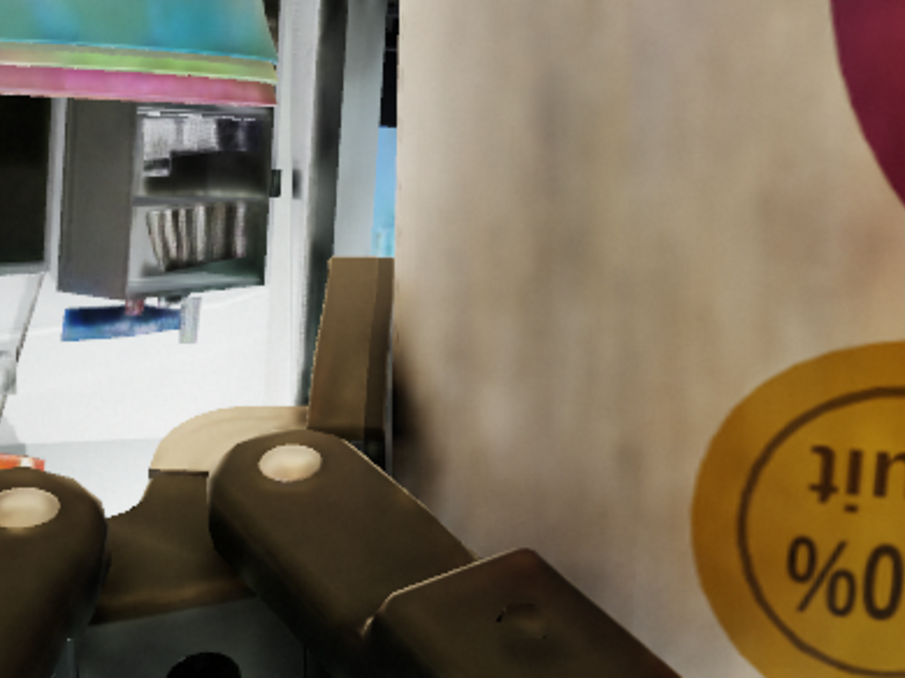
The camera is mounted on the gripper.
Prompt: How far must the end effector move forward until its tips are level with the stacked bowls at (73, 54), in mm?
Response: About 245 millimetres

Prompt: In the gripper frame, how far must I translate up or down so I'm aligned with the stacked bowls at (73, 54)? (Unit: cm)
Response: Down 4.3 centimetres

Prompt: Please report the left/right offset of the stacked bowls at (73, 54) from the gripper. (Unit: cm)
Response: Left 12.9 centimetres

